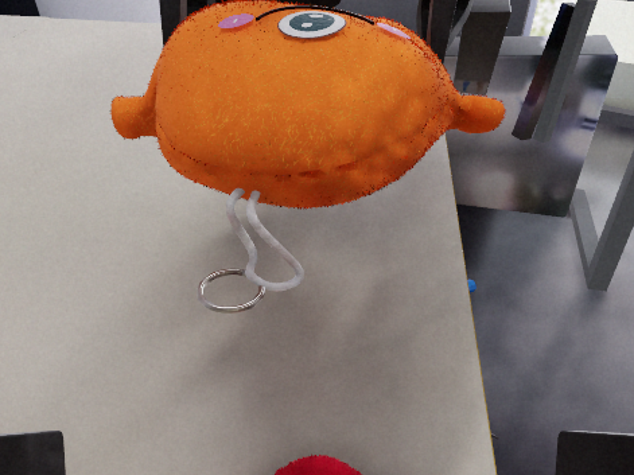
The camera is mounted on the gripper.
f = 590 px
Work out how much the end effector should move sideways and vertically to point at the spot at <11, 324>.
Left by 0.115 m; up by 0.001 m.
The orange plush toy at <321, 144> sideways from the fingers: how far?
Right by 0.002 m.
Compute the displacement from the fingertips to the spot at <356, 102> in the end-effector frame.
Right by 0.010 m; up by 0.073 m; forward by 0.013 m.
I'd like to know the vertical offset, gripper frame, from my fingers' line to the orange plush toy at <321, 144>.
Up by 0.064 m.
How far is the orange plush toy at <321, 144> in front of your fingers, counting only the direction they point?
Roughly 0.010 m.
